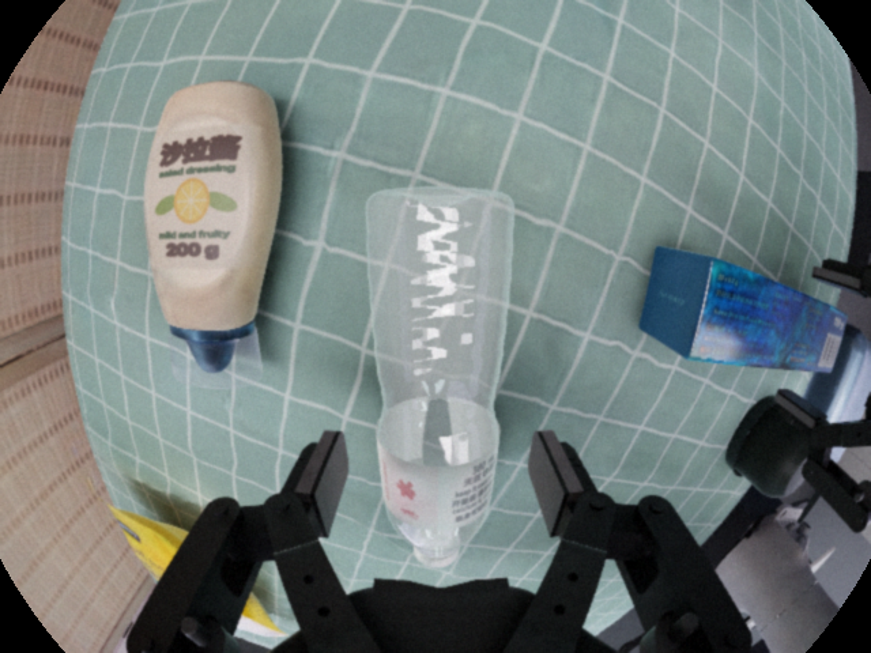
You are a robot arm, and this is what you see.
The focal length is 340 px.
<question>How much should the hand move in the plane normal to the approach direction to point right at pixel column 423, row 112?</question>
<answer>You'd move 0.7 centimeters left and 14.1 centimeters up.</answer>
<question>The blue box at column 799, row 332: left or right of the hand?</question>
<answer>Right, as far as I can tell.</answer>
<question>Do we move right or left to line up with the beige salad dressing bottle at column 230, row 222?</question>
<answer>The answer is left.</answer>
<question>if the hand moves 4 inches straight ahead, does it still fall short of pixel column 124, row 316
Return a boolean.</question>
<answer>false</answer>
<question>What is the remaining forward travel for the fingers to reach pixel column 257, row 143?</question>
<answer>Pixel column 257, row 143 is 2.6 centimeters ahead.</answer>
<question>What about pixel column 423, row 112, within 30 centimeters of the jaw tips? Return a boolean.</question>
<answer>true</answer>
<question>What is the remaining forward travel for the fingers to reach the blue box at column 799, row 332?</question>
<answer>I'd say 1.1 centimeters.</answer>
